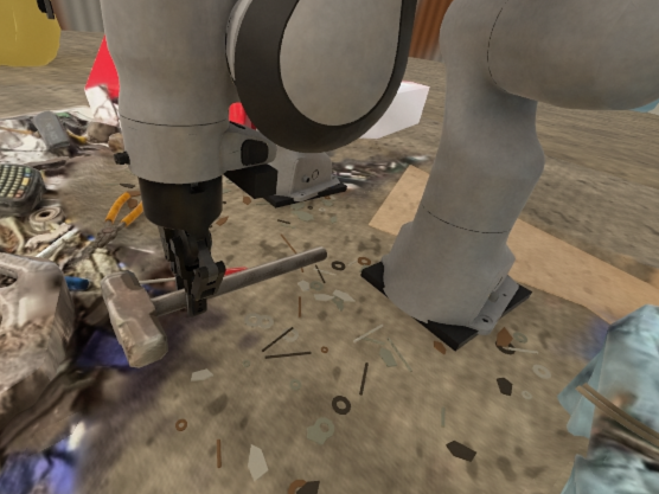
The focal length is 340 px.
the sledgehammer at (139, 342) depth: 29 centimeters
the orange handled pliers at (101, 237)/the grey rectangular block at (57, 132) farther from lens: the grey rectangular block
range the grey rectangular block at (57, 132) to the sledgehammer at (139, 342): 66 centimeters
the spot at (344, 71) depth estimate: 17 centimeters
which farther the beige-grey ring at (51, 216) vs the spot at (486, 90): the beige-grey ring at (51, 216)
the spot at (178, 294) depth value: 36 centimeters
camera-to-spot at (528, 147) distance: 39 centimeters
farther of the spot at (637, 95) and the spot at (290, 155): the spot at (290, 155)
